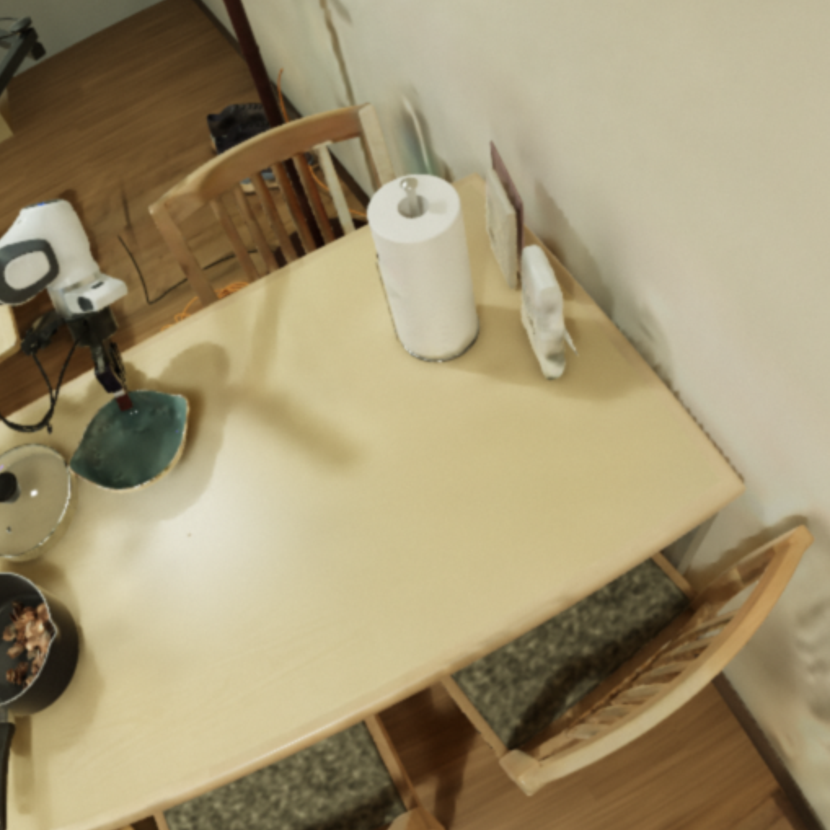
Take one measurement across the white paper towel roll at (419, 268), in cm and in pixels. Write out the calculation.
Real size: about 12.0 cm
Opposite edges: (383, 277), (467, 257)
Size in the image = sqrt((467 - 383)^2 + (277 - 257)^2) = 86 px
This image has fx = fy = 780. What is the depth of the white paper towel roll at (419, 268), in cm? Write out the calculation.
Depth = focal length * real size / size in the image = 780 * 12.0 / 86 = 108.8 cm
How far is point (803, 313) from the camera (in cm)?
73.2
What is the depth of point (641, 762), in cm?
146.4
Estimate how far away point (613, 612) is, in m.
1.251
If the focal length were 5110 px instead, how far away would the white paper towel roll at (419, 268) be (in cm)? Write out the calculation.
Depth = focal length * real size / size in the image = 5110 * 12.0 / 86 = 713.0 cm
